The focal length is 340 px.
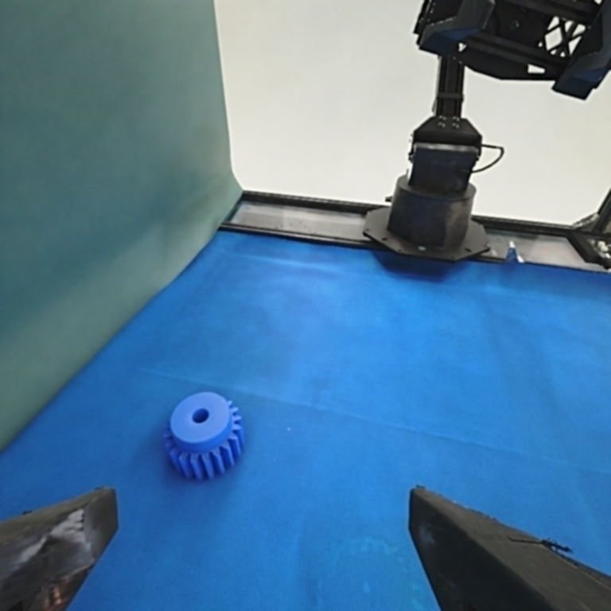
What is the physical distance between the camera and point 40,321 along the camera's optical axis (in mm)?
360

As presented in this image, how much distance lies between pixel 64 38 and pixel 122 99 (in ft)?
0.273

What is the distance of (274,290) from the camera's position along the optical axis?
513mm

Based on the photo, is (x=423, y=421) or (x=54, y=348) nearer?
(x=423, y=421)

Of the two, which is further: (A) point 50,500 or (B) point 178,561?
(A) point 50,500

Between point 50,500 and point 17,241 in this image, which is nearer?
point 50,500

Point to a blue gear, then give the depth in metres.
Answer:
(203, 447), 0.278 metres

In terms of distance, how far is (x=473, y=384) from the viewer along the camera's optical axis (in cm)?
38.1

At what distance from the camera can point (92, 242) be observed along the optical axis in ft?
1.351

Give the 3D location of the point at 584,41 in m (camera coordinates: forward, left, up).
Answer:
(0.248, -0.201, 0.190)

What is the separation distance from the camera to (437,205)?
508mm

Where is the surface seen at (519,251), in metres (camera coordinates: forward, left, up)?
(0.625, -0.388, 0.099)

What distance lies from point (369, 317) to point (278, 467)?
236 millimetres

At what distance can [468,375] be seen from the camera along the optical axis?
0.392 metres

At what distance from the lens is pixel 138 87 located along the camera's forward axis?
0.443 metres

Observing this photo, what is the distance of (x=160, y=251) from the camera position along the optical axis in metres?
0.520

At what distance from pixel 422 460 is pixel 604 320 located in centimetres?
36.5

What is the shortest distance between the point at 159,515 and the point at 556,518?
0.318 metres
